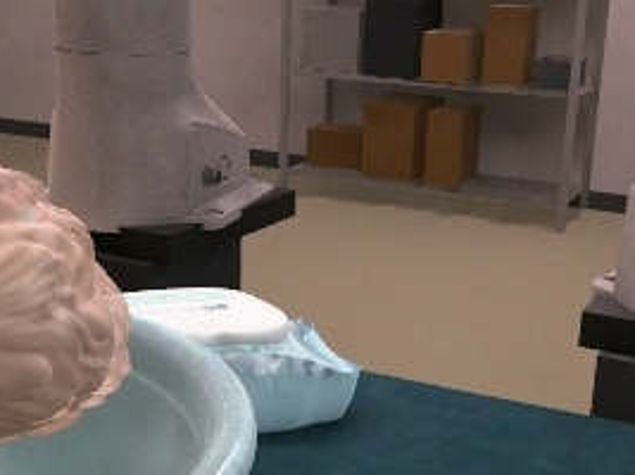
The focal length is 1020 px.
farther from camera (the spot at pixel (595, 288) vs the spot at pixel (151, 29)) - the spot at pixel (151, 29)
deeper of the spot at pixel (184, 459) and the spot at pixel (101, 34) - the spot at pixel (101, 34)
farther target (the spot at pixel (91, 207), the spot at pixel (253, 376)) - the spot at pixel (91, 207)
